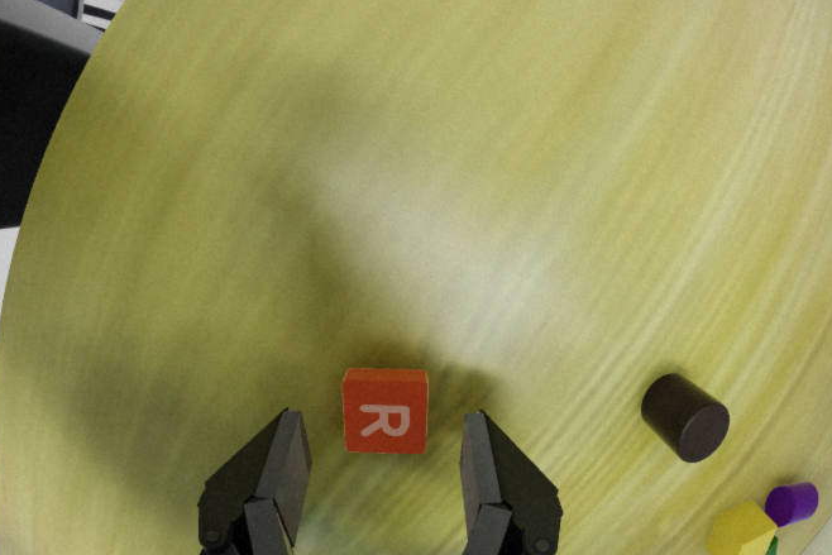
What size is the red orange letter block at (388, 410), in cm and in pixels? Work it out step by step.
Actual span ≈ 3.1 cm
Opposite edges: (342, 410), (427, 410)
Span in pixels = 427 − 342 = 85 px
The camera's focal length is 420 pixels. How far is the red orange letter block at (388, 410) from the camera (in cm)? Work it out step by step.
Depth = focal length × actual span / span in pixels = 420 × 3.1 / 85 = 15.3 cm
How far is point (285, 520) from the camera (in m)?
0.10
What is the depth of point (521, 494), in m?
0.10
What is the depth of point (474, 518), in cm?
10.4
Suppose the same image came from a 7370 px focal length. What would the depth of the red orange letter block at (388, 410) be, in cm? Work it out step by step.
Depth = focal length × actual span / span in pixels = 7370 × 3.1 / 85 = 268.8 cm
